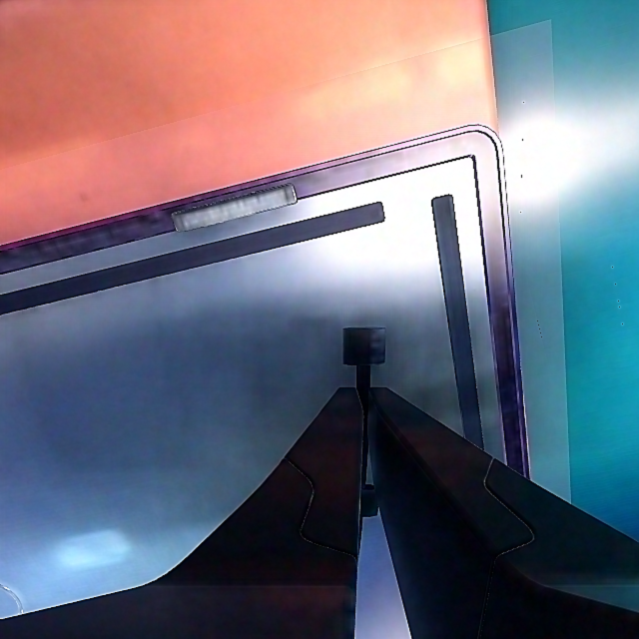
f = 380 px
* **foreground pick, the spot at pixel (25, 546) vs the spot at pixel (28, 108):** The spot at pixel (28, 108)
* **direct distance the spot at pixel (604, 125)–the spot at pixel (28, 108):** 14 cm
* **the spot at pixel (604, 125) camera distance:** 10 cm
* **the spot at pixel (359, 292) camera depth:** 9 cm
